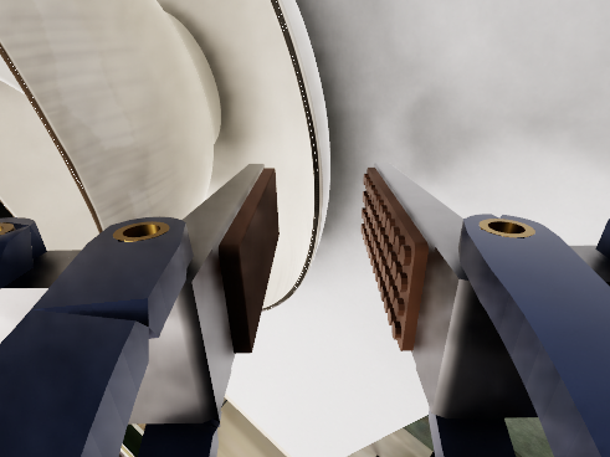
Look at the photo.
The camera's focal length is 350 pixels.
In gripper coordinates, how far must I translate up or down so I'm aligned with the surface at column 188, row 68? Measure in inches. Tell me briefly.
It's 1.3 in up in the gripper's frame.
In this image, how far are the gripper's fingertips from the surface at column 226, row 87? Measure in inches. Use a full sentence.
The straight-line distance between the gripper tips and the surface at column 226, row 87 is 2.8 in.
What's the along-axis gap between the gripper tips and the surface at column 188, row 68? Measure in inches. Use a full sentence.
Counting only the direction the gripper points, the surface at column 188, row 68 is ahead of the jaw tips by 0.9 in.
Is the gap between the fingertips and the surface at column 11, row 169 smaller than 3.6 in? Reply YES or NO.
NO
